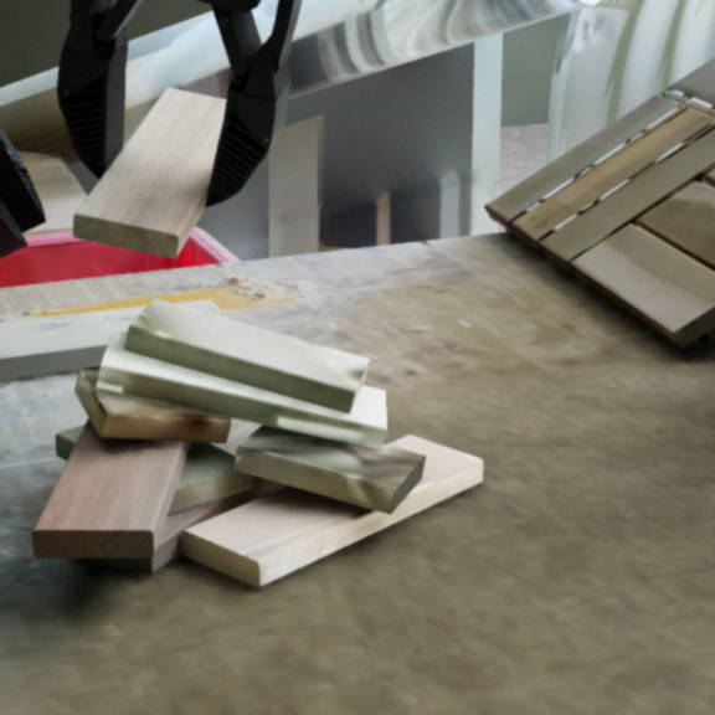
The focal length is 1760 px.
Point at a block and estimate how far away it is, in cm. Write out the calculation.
Pixel: (186, 327)
Edges: (132, 322), (361, 387)
Apparent size = √((361 - 132)² + (387 - 322)²) = 238 px
True size ≈ 10.7 cm
Distance = focal length · true size / apparent size = 1760 · 10.7 / 238 = 79.1 cm
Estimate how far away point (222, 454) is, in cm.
79.7
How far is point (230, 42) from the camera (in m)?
0.771
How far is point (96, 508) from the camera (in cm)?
71.0
